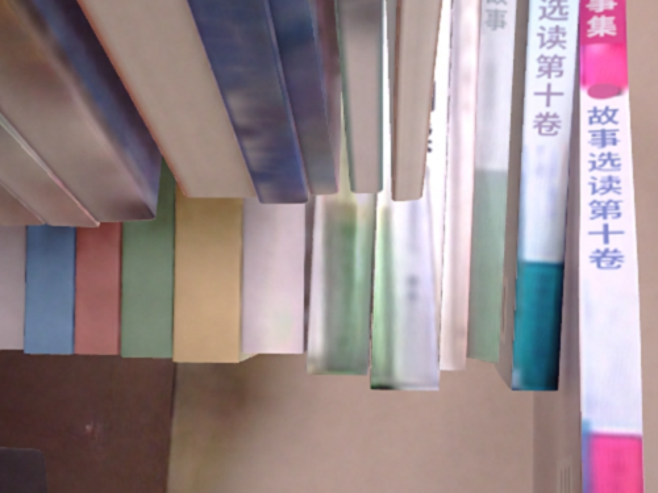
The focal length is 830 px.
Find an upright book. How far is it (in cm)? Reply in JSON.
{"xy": [48, 292], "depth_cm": 27.7}
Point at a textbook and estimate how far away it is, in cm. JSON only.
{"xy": [361, 117], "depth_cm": 14.6}
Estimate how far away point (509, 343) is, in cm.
28.5
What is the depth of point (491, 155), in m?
0.276
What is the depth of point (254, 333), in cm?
27.8
